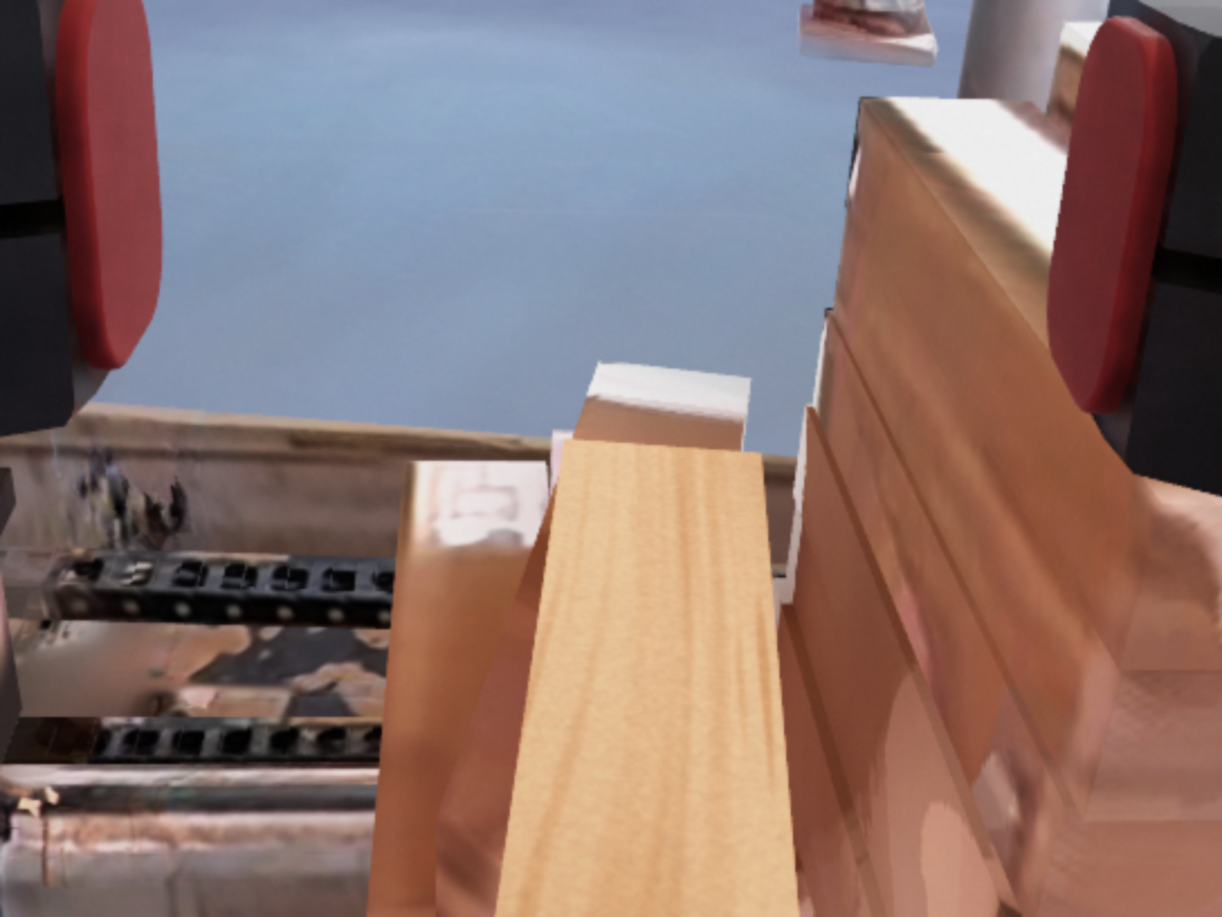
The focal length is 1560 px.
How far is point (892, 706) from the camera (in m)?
0.325
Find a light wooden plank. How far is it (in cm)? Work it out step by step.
Pixel: (688, 727)
Edges: (530, 677), (778, 677)
Apparent size = 778 - 530 = 248 px
Physical size ≈ 4.2 cm
Depth = focal length * physical size / apparent size = 1560 * 4.2 / 248 = 26.4 cm
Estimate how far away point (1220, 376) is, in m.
0.131
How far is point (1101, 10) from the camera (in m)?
0.550
